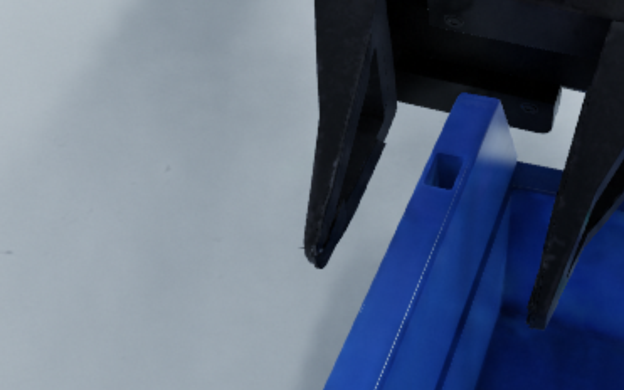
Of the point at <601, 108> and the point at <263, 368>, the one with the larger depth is the point at <263, 368>.
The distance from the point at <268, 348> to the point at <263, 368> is 0.8 cm.
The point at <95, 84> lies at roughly 45.5 cm from the camera.
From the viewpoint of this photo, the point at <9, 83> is 46.1 cm away.
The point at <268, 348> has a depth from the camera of 34.7 cm.
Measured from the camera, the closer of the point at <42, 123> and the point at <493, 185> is the point at <493, 185>.
